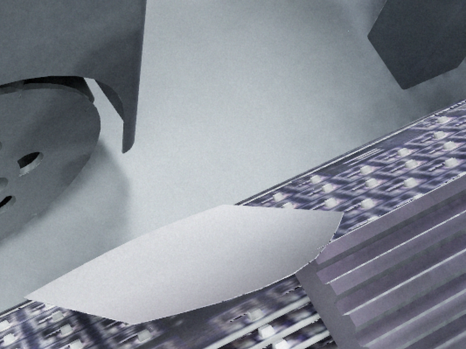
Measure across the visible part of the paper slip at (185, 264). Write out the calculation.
Real span ~ 9.0 cm
Opposite edges: (61, 307), (343, 212)
Span in the image = sqrt((343 - 61)**2 + (307 - 212)**2) = 298 px
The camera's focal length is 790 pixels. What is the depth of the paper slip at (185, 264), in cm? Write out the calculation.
Distance from the camera = focal length * real span / span in the image = 790 * 9.0 / 298 = 23.9 cm
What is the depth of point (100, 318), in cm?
27.2
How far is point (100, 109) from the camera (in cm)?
56.2
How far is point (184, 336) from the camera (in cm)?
23.1
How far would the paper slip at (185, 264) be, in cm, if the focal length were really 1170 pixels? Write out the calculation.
Distance from the camera = focal length * real span / span in the image = 1170 * 9.0 / 298 = 35.3 cm
